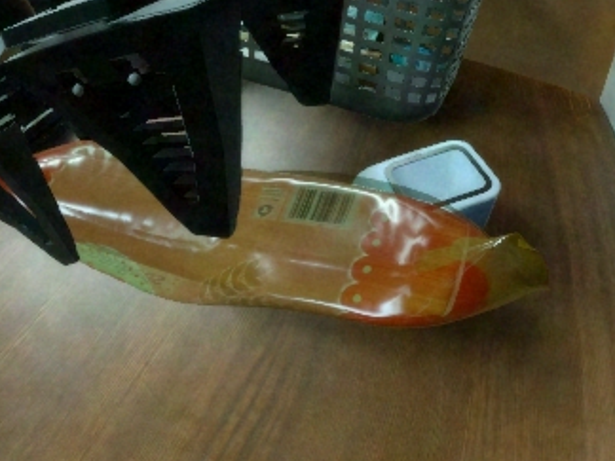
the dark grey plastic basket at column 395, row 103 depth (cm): 63.7
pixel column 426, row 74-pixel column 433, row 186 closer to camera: pixel column 433, row 186
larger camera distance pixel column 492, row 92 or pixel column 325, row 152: pixel column 492, row 92
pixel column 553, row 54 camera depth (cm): 87.0
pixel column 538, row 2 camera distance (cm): 82.8
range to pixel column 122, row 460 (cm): 30.1
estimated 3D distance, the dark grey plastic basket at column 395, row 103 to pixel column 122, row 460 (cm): 50.5
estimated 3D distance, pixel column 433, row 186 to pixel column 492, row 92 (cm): 42.4
